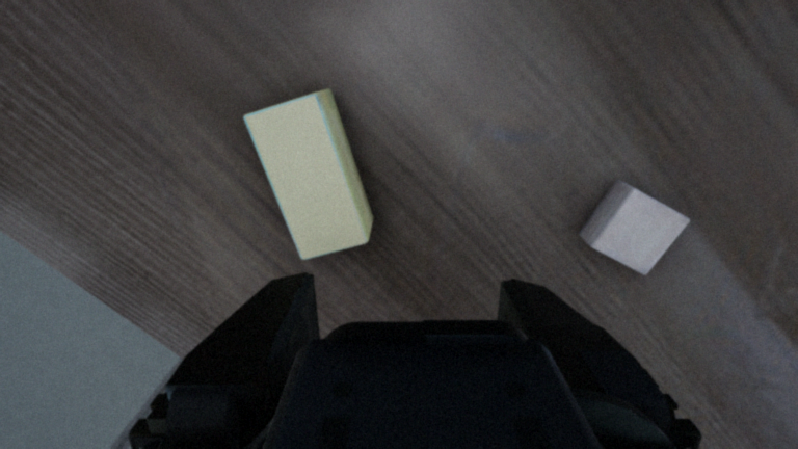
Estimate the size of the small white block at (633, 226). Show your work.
True span ≈ 2.9 cm
Edge pixels: (616, 259), (650, 197)
Span in the image = √((650 - 616)² + (259 - 197)²) = 71 px
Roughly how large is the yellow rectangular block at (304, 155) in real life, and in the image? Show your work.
True span ≈ 5.9 cm
Edge pixels: (286, 102), (336, 251)
Span in the image = √((336 - 286)² + (251 - 102)²) = 157 px
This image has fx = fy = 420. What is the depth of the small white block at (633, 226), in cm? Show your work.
Distance = focal length · true span / span in the image = 420 · 2.9 / 71 = 17.2 cm
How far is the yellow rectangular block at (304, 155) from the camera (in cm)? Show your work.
Distance = focal length · true span / span in the image = 420 · 5.9 / 157 = 15.8 cm
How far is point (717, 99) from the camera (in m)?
0.170
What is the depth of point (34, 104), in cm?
17.7
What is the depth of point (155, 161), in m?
0.185
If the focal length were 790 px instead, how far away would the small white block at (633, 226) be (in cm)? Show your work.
Distance = focal length · true span / span in the image = 790 · 2.9 / 71 = 32.3 cm
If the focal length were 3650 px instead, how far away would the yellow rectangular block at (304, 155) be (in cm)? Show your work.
Distance = focal length · true span / span in the image = 3650 · 5.9 / 157 = 137.2 cm
